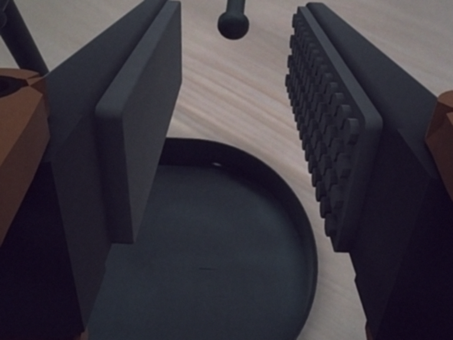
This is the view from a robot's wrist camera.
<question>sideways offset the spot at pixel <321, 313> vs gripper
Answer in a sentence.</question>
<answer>Seen from the wrist camera, the spot at pixel <321, 313> is offset from the fingertips by 55 mm to the right.</answer>
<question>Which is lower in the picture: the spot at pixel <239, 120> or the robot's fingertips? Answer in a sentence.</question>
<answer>The spot at pixel <239, 120> is lower in the picture.</answer>
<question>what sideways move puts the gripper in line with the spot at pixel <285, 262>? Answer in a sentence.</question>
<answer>I need to move sideways to line up with the spot at pixel <285, 262>, and the move is 34 mm to the right.</answer>
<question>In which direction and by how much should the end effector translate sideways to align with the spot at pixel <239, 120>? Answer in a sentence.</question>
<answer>Measured sideways from the fingers, the position of the spot at pixel <239, 120> is 5 mm to the right.</answer>
